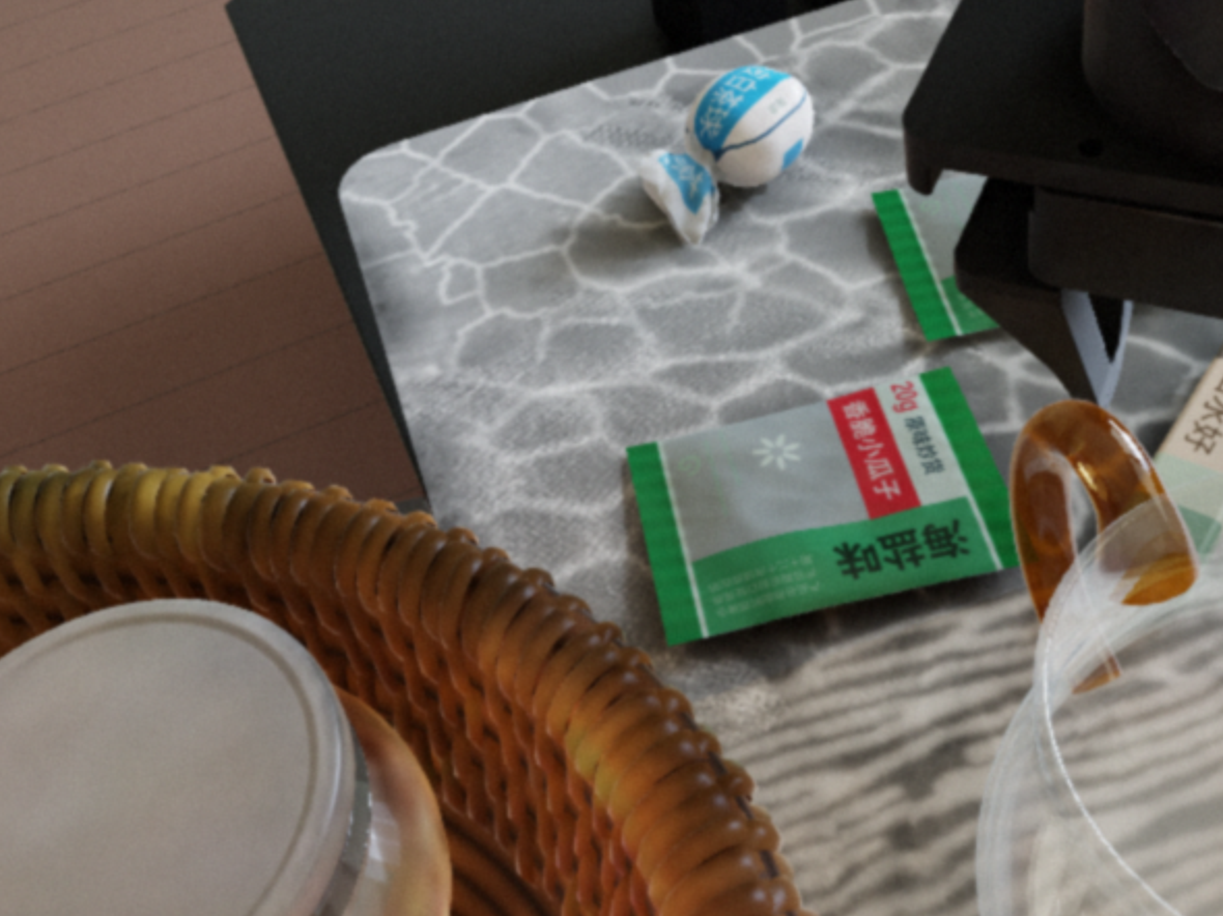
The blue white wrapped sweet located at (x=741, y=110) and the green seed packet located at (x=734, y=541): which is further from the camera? Between the blue white wrapped sweet located at (x=741, y=110) and the green seed packet located at (x=734, y=541), the object deeper in the scene is the blue white wrapped sweet.
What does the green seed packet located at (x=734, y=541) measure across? The green seed packet located at (x=734, y=541) is approximately 0.085 meters in width.
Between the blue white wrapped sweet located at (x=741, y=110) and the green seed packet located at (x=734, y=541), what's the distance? Measured in 3D, the distance from the blue white wrapped sweet located at (x=741, y=110) to the green seed packet located at (x=734, y=541) is 0.141 meters.
